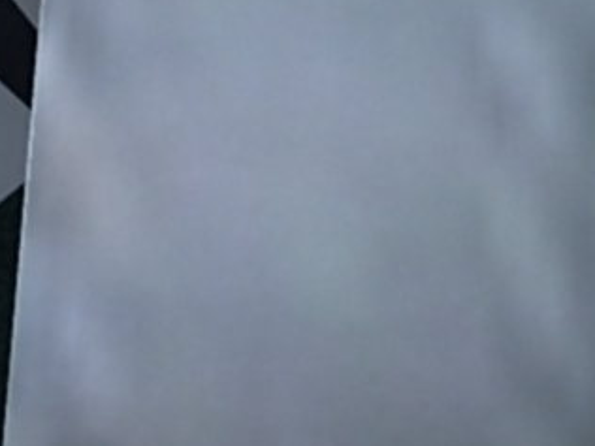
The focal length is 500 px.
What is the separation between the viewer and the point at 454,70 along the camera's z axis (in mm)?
71

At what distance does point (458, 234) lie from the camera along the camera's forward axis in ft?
0.214

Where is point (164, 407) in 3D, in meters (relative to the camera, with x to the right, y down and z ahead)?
(-0.017, 0.023, 0.058)

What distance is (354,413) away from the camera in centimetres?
5.9

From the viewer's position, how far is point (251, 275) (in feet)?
0.206

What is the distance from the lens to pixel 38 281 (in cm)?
6.1

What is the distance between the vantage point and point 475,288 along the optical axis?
0.209 ft

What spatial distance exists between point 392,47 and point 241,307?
3.9cm

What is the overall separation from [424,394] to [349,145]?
3.3 centimetres

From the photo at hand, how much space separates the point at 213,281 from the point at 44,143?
0.097 feet

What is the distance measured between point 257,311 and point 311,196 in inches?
0.64

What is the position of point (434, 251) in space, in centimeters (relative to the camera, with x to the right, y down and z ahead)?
(1.7, 0.4, 6.5)

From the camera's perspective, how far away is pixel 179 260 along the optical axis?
63 millimetres

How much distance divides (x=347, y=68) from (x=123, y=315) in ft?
0.142

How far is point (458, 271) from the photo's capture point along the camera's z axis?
64 mm

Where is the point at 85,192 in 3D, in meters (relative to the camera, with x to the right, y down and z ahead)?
(-0.028, -0.004, 0.065)

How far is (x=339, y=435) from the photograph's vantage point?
0.058 metres

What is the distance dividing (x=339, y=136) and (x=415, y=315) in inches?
0.98
